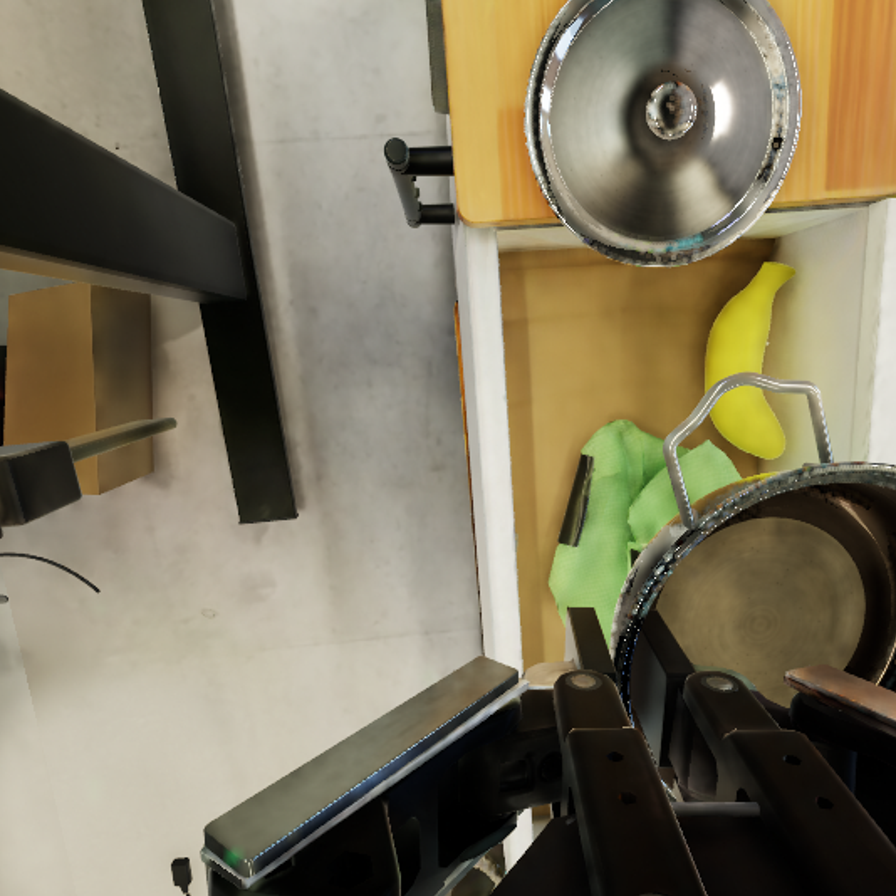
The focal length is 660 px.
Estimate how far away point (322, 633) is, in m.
0.882
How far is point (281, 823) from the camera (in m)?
0.080
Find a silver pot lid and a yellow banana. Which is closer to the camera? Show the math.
Silver pot lid: pixel (703, 156), depth: about 23.5 cm
Yellow banana: pixel (739, 316), depth: about 32.4 cm
Comparison: 23.5 < 32.4
Closer to the camera: silver pot lid
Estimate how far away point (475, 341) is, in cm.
26.2
